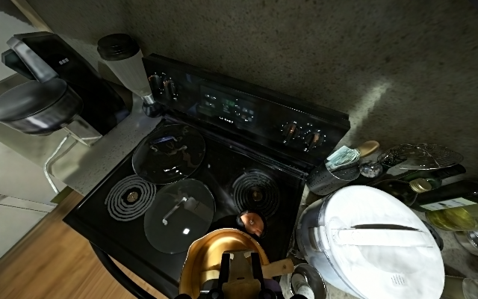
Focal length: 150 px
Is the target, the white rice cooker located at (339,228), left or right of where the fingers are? Right.
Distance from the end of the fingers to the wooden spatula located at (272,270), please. 11.9in.
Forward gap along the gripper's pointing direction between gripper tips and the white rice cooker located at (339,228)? 9.1in.
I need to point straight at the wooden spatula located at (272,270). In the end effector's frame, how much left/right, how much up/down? 3.1in right / 7.2in down.
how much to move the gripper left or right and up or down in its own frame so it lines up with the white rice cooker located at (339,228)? 9.5in right / 3.3in down.
